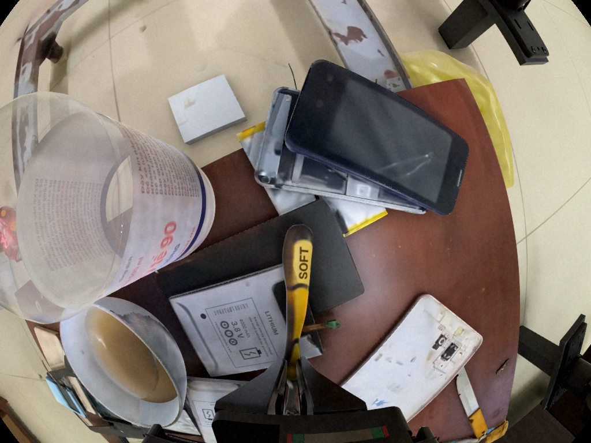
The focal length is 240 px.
(1) Nearer to camera: the white phone back cover at (423, 370), or the flat white box at (209, 116)?
(1) the flat white box
(2) the white phone back cover
Solution: 2
(2) For this image, determine the depth of the black phone at (325, 119).
(1) 62 mm
(2) 129 mm
Solution: 2
(3) Who is nearer to the camera, the white bowl at (130, 371) or the point at (434, 423)?
(1) the point at (434, 423)
(2) the white bowl at (130, 371)
Solution: 2
